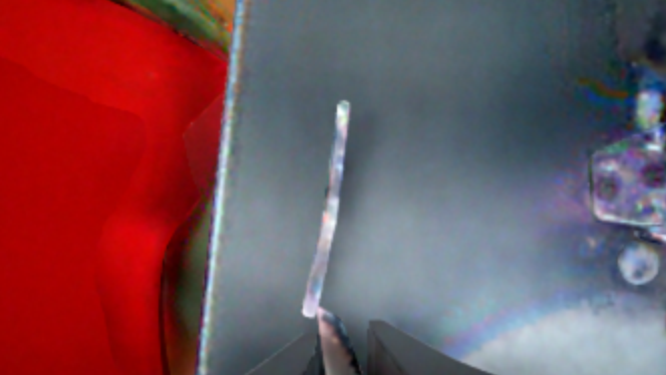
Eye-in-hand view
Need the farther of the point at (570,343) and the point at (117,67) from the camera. point at (117,67)
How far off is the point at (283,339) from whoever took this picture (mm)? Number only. 94
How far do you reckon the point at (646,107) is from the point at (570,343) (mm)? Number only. 48
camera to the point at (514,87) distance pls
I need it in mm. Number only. 101
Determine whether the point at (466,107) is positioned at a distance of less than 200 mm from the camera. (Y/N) Y
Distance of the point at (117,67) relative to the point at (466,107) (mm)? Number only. 137
